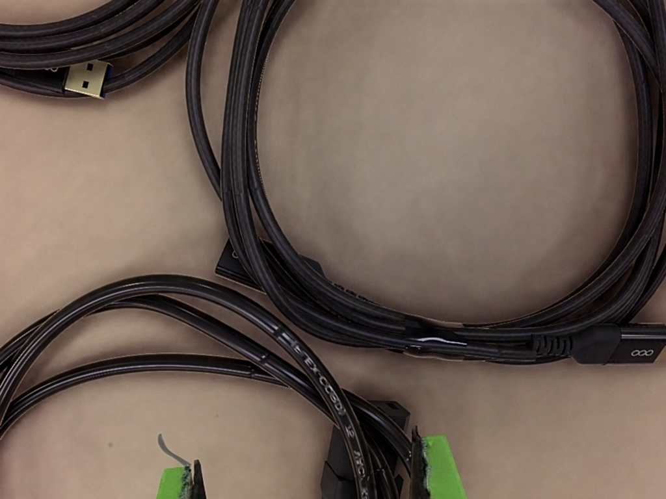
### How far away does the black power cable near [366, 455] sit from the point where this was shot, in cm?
Around 19.9 centimeters

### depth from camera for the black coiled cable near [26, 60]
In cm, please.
Around 20.7 centimeters

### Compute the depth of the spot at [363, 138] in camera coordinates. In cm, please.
Around 23.0 centimeters

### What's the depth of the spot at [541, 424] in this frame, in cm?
Around 23.0 centimeters

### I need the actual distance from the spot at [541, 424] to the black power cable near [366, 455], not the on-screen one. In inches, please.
Around 2.8 inches

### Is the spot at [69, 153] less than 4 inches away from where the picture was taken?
No

